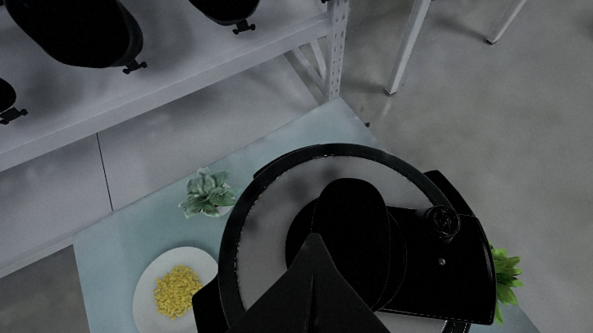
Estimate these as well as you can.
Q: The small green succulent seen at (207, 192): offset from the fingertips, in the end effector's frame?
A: 7.4 inches to the left, 6.1 inches down, 11.1 inches forward.
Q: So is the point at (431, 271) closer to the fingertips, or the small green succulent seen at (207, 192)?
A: The point at (431, 271).
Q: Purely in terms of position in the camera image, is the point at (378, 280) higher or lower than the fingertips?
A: Lower.
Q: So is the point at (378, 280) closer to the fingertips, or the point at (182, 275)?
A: The point at (378, 280).
